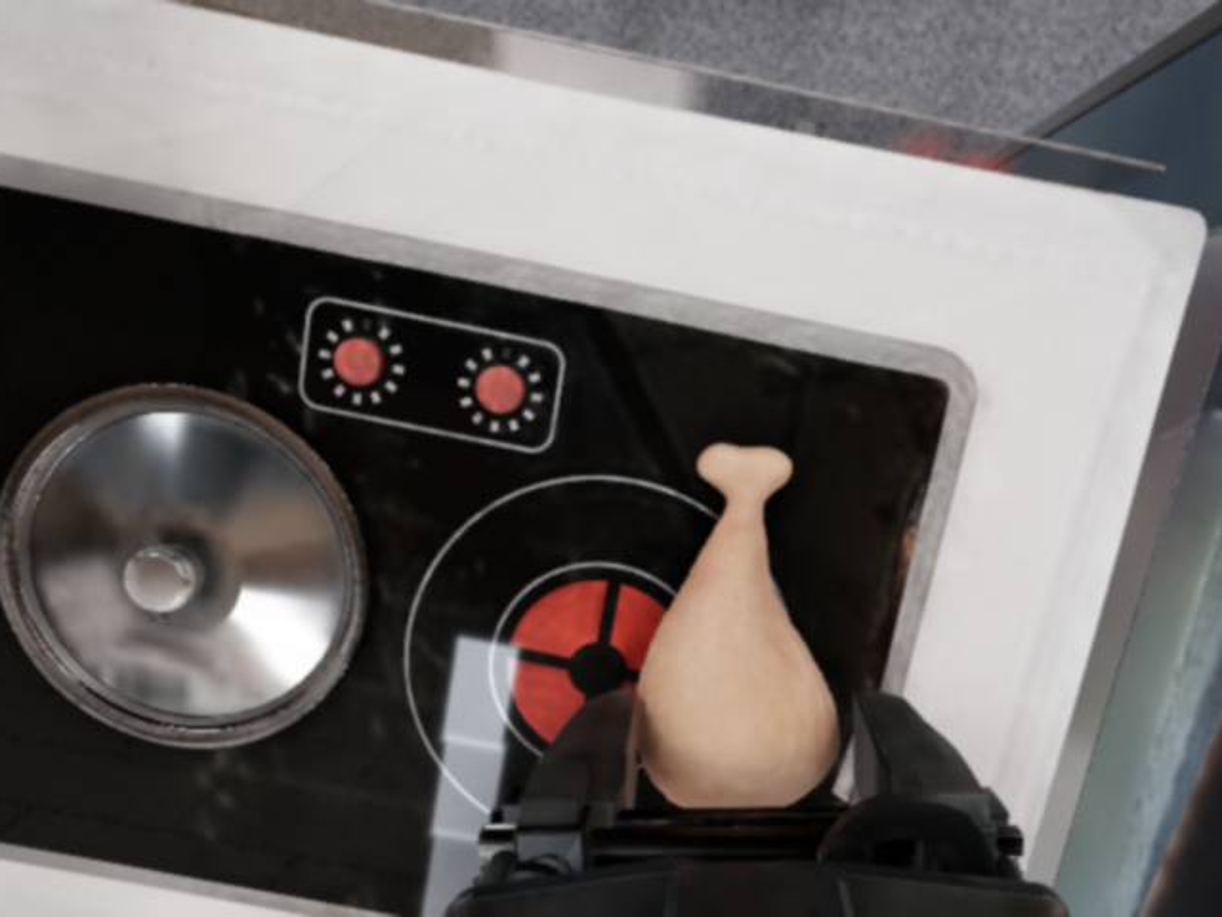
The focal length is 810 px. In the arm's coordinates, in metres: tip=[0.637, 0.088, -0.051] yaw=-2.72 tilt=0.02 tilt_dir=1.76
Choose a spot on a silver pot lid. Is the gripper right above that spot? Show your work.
Silver pot lid: at (178, 570)
Spot straight below the gripper: (743, 687)
Offset right in the picture ≈ -0.143 m
Offset up in the picture ≈ 0.037 m
Picture right, in the arm's axes = (cos(yaw), sin(yaw)) = (cos(-2.72), sin(-2.72)) = (-0.912, -0.409)
Picture up, in the arm's axes = (-sin(yaw), cos(yaw)) = (0.409, -0.912)
Move = offset right × picture right + offset up × picture up = -0.143 × (-0.912, -0.409) + 0.037 × (0.409, -0.912) = (0.146, 0.025) m
Goal = tip + move = (0.637, 0.088) + (0.146, 0.025) = (0.783, 0.113) m
Distance to move = √(0.146² + 0.025²) = 0.148 m
Lined up (within 0.02 m)? 0.148 ≥ 0.02, so no
